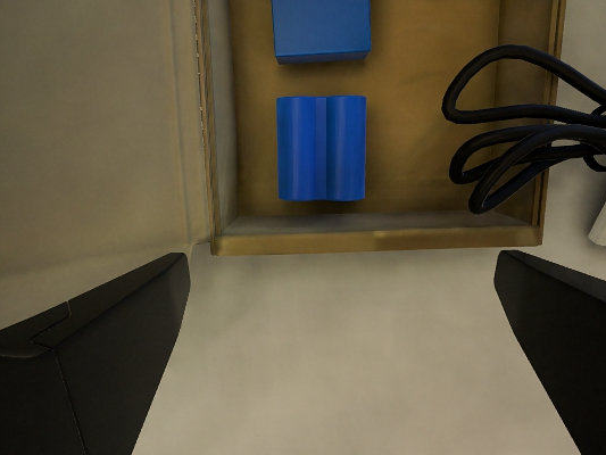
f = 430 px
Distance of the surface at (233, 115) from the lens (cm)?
Approximately 18.7 cm
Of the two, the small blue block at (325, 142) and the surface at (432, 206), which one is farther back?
The surface at (432, 206)
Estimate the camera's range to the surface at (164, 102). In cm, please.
Approximately 14.1 cm
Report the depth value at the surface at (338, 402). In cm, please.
Approximately 22.3 cm
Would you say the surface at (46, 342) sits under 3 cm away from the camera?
No
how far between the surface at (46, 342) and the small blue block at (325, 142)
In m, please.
Approximately 0.119 m
